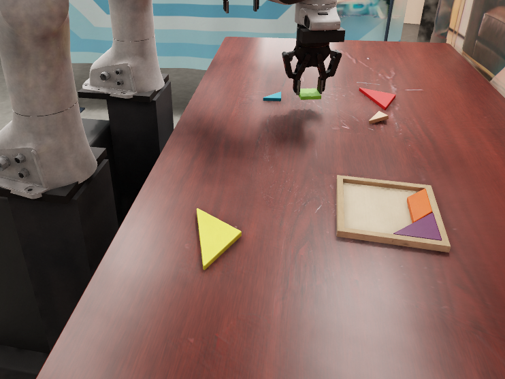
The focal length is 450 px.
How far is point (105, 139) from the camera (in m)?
1.236
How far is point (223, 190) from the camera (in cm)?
79.9
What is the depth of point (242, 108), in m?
1.113
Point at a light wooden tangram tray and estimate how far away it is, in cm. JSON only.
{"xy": [369, 208], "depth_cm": 73.9}
